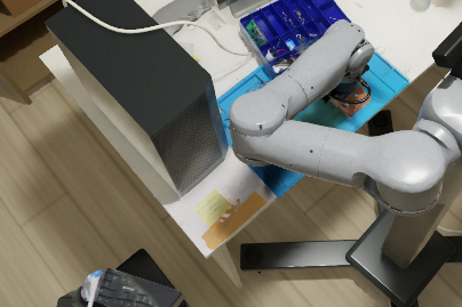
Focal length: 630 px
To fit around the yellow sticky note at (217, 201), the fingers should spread 0.07 m.
